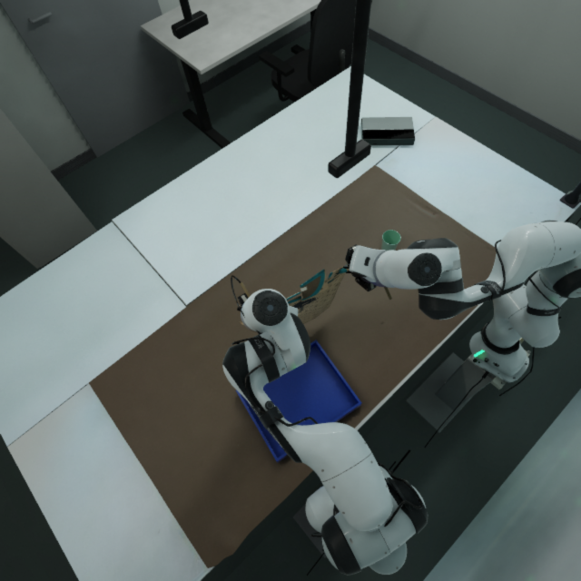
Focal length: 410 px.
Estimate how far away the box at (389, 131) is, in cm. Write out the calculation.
Physical span ≈ 26.2 cm
Endpoints: (361, 131), (413, 131)
Apparent span = 413 - 361 = 52 px
Depth = focal length · physical span / apparent span = 410 · 26.2 / 52 = 206.6 cm
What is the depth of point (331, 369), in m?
1.546
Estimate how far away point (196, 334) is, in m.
1.652
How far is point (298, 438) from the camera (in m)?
0.760
